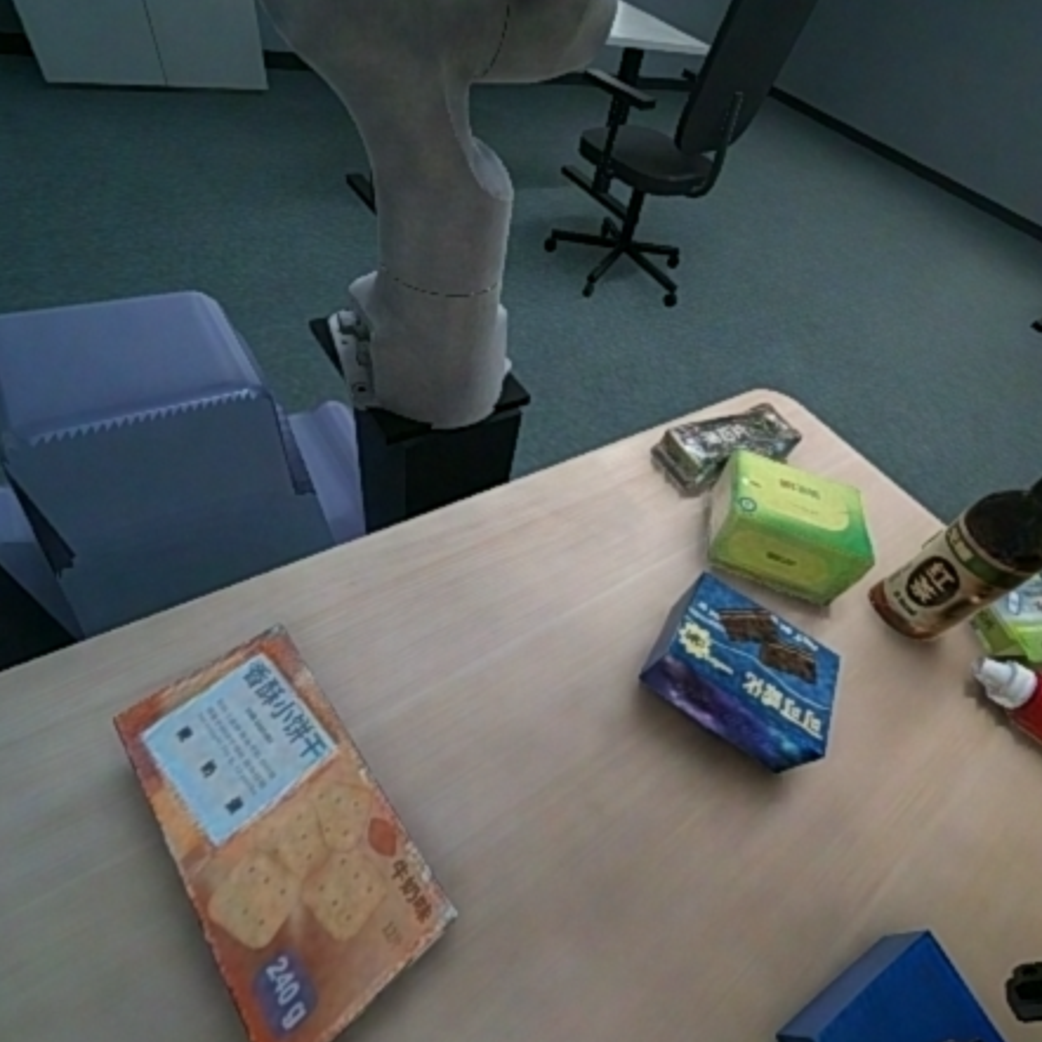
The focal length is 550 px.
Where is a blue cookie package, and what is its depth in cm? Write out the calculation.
Location: (717, 630)
Edge pixels: (714, 731), (787, 622)
Apparent size = sqrt((787 - 714)**2 + (731 - 622)**2) = 131 px
Real size ~ 10.2 cm
Distance = focal length * real size / apparent size = 550 * 10.2 / 131 = 42.8 cm
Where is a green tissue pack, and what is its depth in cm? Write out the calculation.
Location: (790, 533)
Edge pixels: (772, 586), (810, 473)
Apparent size = sqrt((810 - 772)**2 + (586 - 473)**2) = 119 px
Real size ~ 11.4 cm
Distance = focal length * real size / apparent size = 550 * 11.4 / 119 = 52.7 cm
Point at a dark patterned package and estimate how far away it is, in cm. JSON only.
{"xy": [706, 446], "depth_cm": 58.9}
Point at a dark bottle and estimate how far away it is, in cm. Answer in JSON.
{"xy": [941, 595], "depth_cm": 48.5}
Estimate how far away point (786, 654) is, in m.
0.422
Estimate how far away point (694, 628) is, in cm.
42.0
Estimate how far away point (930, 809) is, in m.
0.429
